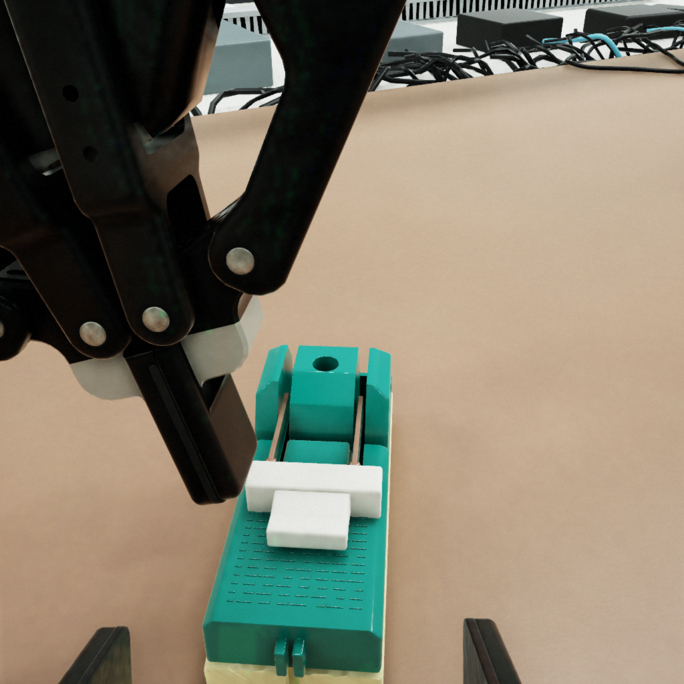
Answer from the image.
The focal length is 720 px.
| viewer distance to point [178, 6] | 107 mm |
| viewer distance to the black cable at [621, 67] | 793 mm |
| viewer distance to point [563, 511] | 245 mm |
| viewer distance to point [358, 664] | 179 mm |
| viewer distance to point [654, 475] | 259 mm |
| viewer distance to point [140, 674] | 197 mm |
